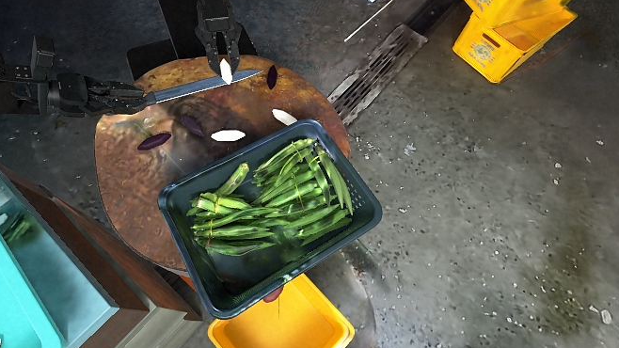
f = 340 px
depth of the yellow plastic crate at (491, 55) = 188.3 centimetres
the point at (19, 222) range from camera = 57.6 centimetres
further back: the point at (492, 22) or the large steel knife at (184, 90) = the point at (492, 22)
distant one of the point at (219, 298), the point at (291, 80) = the point at (291, 80)
the point at (277, 82) camera range = 83.9 centimetres
distance from camera to the point at (330, 130) = 79.7 centimetres
